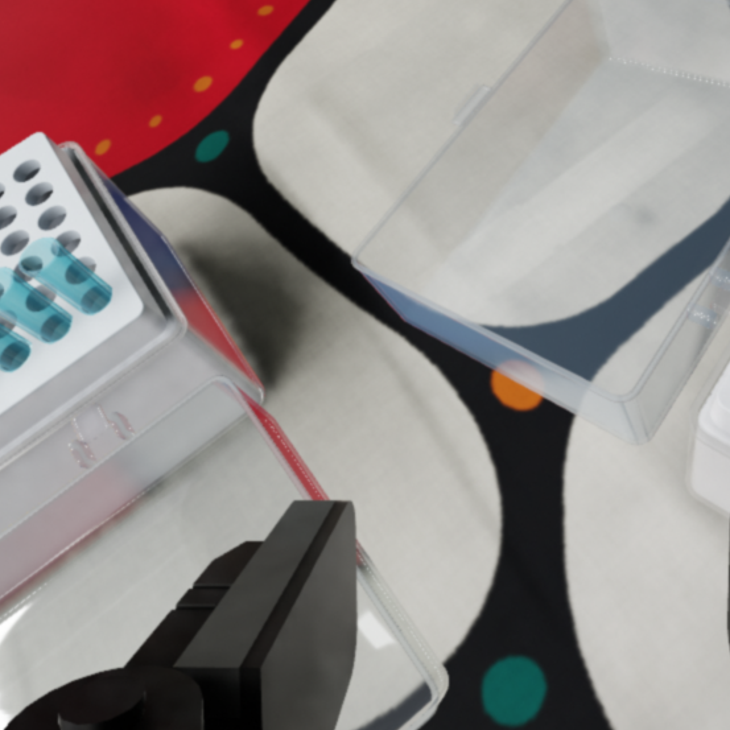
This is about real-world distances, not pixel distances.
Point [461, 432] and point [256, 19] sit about 202 millimeters from each other.
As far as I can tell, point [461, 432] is 205 millimeters from the camera.
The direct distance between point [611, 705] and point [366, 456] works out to 86 millimeters.
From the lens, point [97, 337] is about 179 millimeters away.
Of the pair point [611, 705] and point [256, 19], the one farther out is point [256, 19].
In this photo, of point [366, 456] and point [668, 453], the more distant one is point [366, 456].
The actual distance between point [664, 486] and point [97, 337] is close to 138 millimeters.
